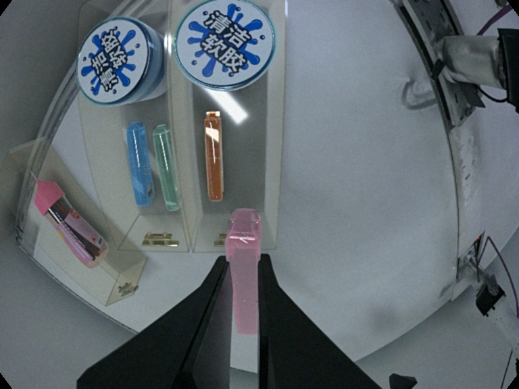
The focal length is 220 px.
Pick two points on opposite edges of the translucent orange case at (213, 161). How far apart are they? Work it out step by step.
Real size ≈ 7.6 cm
Edge pixels: (212, 120), (215, 201)
Apparent size = √((215 - 212)² + (201 - 120)²) = 81 px
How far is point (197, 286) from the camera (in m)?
0.31
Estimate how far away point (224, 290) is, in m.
0.07
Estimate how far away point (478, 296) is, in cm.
33.4
